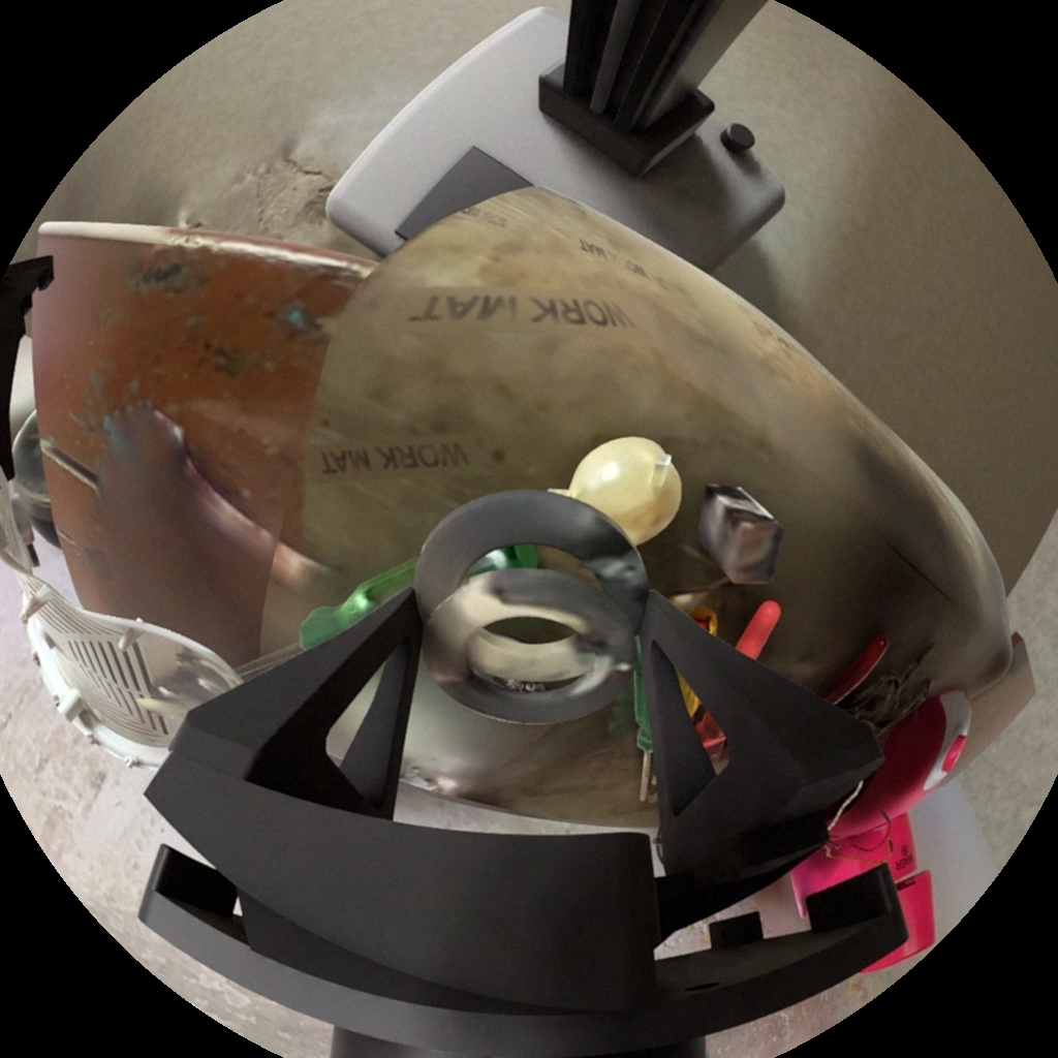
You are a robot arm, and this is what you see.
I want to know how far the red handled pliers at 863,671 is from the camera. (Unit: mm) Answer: 198 millimeters
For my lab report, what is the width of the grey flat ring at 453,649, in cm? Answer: 6.6 centimeters
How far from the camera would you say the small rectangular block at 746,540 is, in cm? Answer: 12.4 centimeters
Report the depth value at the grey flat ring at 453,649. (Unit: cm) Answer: 11.5 centimeters
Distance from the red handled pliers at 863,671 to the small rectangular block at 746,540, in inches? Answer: 7.8 inches
